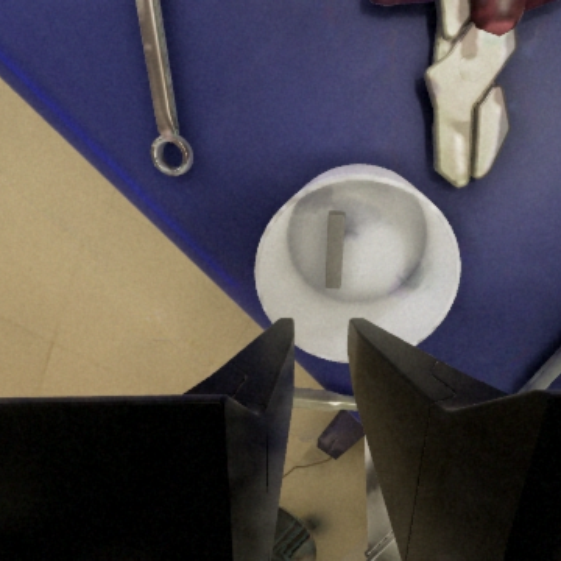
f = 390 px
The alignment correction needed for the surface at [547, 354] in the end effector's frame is 11.2 cm right and 4.4 cm down.
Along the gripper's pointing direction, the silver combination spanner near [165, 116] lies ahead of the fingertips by 6.9 cm.
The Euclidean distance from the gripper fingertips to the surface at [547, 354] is 13.3 cm.
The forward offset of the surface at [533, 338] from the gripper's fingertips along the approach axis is 5.6 cm.
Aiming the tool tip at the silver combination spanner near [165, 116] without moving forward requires 5.5 cm left and 6.1 cm up.
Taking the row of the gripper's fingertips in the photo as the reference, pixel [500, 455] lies below it.
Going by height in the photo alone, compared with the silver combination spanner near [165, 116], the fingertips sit lower.
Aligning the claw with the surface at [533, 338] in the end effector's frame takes 10.4 cm right and 3.6 cm down.
